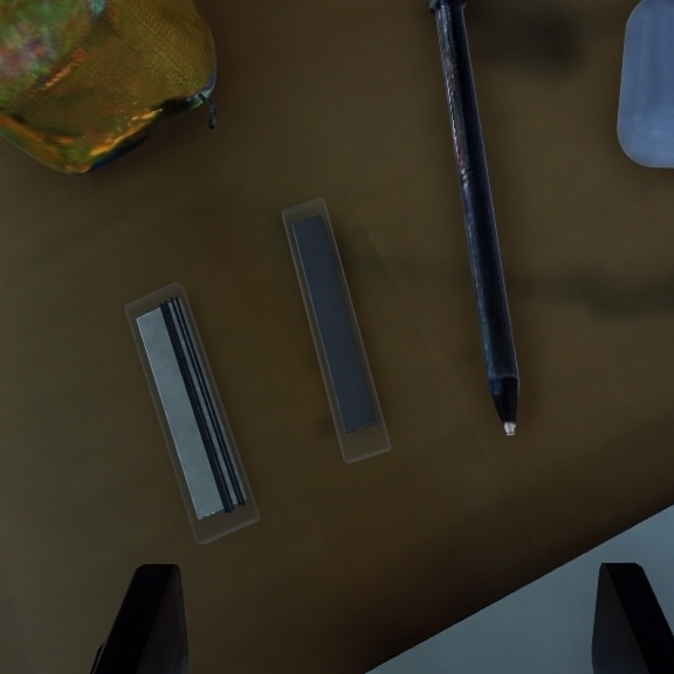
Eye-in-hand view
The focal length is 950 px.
The arm brings its fingertips to the dark pen at (463, 93) by translating the gripper 1.9 centimetres to the right, 7.8 centimetres up and 10.2 centimetres forward.
The arm brings its fingertips to point (108, 158) by translating the gripper 7.9 centimetres to the left, 5.9 centimetres up and 12.2 centimetres forward.
The arm brings its fingertips to the small clear rectangular strip at (186, 377) by translating the gripper 5.2 centimetres to the left, 0.9 centimetres up and 8.0 centimetres forward.
